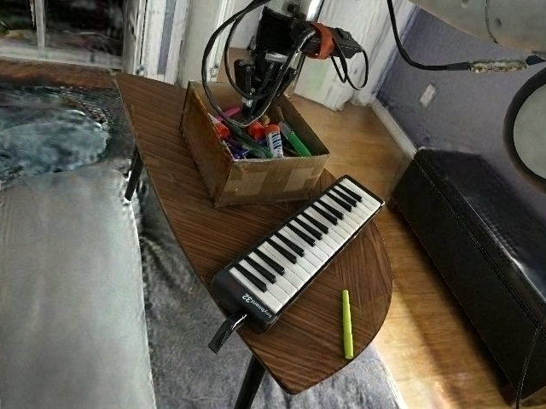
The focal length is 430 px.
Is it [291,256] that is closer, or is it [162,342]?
[291,256]

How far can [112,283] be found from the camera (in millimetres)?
924

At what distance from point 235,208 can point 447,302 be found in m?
1.740

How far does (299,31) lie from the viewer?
0.594 meters

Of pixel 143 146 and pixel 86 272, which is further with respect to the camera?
pixel 86 272

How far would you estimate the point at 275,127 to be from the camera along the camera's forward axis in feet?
2.616

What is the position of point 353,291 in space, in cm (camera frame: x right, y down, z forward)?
(12.9, 14.1, 69.2)

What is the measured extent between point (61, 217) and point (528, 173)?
3.283ft

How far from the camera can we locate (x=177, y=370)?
38.58 inches

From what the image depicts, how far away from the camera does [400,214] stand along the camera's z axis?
256.3 cm

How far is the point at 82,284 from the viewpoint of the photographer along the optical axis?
88.6 centimetres

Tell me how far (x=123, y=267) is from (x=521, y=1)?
890 millimetres

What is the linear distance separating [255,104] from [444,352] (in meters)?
1.634

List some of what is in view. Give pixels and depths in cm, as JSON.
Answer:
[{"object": "ballpoint pen", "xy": [251, 142], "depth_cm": 76.9}, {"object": "lime highlighter", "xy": [346, 309], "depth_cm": 64.6}, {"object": "curved black attachment", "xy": [236, 318], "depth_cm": 54.7}]

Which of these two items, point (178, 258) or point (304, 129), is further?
point (178, 258)

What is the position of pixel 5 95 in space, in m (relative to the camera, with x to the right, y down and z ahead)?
(-0.976, -0.397, 1.540)

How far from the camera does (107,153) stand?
57.57 inches

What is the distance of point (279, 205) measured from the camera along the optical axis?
786mm
